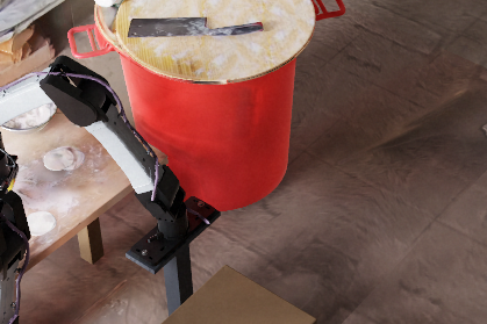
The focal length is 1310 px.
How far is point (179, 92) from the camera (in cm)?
293.5
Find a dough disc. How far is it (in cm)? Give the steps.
Pixel: (55, 158)
Endpoints: (44, 159), (74, 159)
Size in pixels = 74 - 44 = 30 px
Real size ≈ 6.7 cm
Distance = focal length * real size / size in pixels = 1310 * 6.7 / 30 = 292.6 cm
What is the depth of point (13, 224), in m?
2.241
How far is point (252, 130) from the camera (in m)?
3.046
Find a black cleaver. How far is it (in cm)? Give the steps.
Pixel: (185, 27)
Endpoints: (129, 28), (262, 25)
Size in pixels = sqrt((262 - 129)^2 + (28 - 25)^2) = 133 px
Real size ≈ 29.9 cm
Distance = focal length * real size / size in pixels = 1310 * 29.9 / 133 = 294.5 cm
